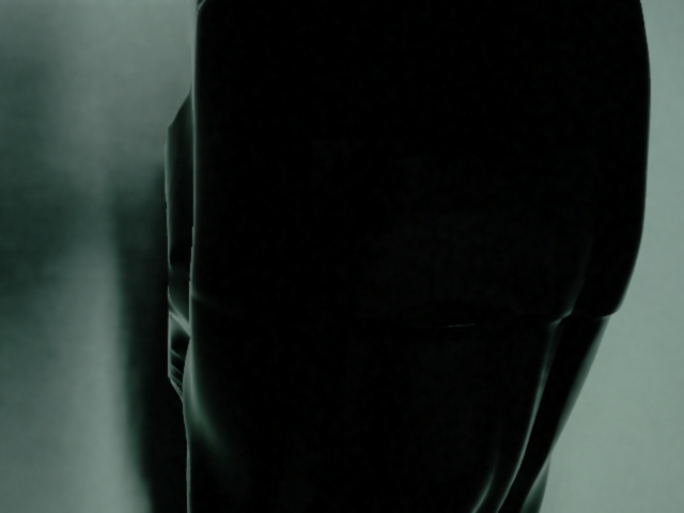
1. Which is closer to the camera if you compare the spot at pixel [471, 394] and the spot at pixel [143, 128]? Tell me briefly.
I'd say the spot at pixel [471, 394].
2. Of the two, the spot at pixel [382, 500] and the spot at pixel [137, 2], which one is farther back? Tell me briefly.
It would be the spot at pixel [137, 2].
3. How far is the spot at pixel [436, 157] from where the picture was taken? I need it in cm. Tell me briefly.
The spot at pixel [436, 157] sits about 6.4 centimeters away.
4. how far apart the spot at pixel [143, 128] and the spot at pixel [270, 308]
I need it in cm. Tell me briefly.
10.3 centimeters or so.
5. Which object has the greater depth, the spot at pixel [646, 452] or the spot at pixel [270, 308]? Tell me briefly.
The spot at pixel [646, 452] is deeper.
